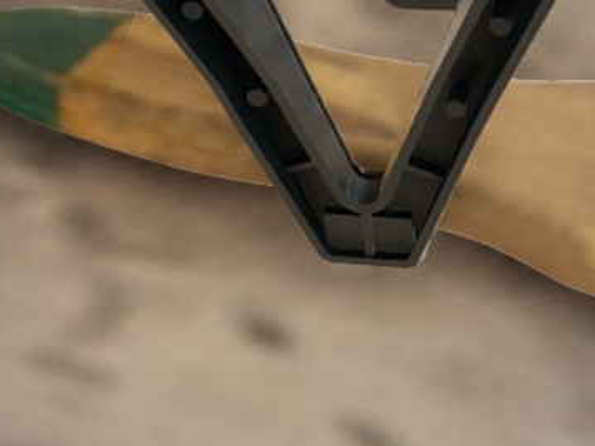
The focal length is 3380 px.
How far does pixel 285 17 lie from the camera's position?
51.1cm

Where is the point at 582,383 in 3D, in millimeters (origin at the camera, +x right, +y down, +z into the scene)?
(39, 22, 459)

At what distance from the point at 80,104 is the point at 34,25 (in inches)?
0.66

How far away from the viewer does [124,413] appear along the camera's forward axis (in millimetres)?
439

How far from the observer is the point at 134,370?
44.5 centimetres

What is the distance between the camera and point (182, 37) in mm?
421

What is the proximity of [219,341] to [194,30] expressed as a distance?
0.160 ft

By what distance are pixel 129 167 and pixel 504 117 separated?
2.10 inches

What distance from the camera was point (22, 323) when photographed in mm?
448

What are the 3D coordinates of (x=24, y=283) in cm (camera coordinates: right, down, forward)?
(-3.7, 0.8, 45.5)

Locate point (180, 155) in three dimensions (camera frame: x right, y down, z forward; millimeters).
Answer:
(-16, -9, 470)

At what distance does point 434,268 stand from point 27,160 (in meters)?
0.059

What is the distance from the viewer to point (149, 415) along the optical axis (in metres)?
0.440

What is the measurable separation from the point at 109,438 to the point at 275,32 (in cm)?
5.7

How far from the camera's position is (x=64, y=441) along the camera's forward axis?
43.3cm

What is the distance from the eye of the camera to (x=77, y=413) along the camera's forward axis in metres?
0.437

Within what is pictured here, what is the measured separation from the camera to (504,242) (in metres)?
0.466

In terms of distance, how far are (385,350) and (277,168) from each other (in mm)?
33
